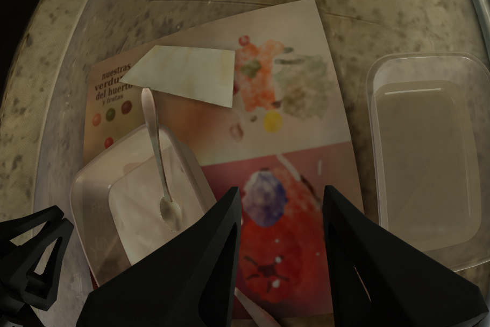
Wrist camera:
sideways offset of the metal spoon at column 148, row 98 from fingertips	0.094 meters left.
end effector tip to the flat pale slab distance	0.192 meters.
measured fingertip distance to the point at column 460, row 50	0.235 meters.
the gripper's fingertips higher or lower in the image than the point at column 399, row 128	Lower.
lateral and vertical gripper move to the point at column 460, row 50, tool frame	0.182 meters right, 0.047 meters up.
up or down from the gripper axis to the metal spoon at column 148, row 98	Up.
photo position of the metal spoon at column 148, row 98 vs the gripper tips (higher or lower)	Higher.
